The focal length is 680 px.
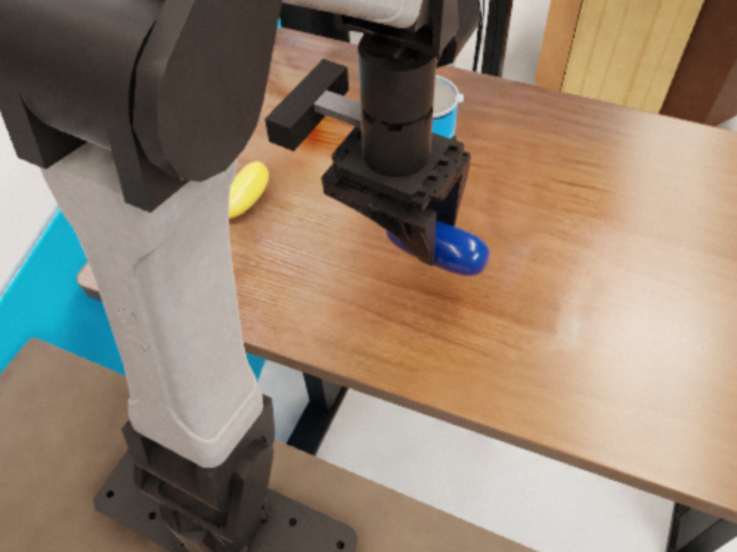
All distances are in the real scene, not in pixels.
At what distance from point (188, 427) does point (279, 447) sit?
20.9 centimetres

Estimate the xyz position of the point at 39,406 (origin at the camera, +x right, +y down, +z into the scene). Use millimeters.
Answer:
(-289, 115, 592)

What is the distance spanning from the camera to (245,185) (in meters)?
0.716

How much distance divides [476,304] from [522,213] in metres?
0.130

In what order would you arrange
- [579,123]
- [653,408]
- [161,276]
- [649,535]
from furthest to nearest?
[649,535], [579,123], [653,408], [161,276]

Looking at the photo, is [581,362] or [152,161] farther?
[581,362]

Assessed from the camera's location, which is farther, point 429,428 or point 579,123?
point 429,428

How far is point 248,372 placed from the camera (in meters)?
0.391

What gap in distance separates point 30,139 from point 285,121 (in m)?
0.309

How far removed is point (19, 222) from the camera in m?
1.741

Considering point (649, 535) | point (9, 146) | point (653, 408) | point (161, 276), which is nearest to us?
point (161, 276)

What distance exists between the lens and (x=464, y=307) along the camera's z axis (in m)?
0.655

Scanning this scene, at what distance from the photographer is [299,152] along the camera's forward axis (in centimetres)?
78.9

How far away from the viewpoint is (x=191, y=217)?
0.272 meters

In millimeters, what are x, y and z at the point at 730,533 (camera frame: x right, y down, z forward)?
(558, 397, 1042)

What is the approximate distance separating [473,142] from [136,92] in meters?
0.616

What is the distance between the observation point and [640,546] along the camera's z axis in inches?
48.19

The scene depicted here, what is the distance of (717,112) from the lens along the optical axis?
1.793 metres

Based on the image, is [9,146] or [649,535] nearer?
[649,535]

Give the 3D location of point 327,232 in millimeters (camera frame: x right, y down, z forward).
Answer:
(-44, -46, 717)

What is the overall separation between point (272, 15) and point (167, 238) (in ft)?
0.307

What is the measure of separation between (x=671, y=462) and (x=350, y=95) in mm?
549

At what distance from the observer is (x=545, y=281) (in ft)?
2.197
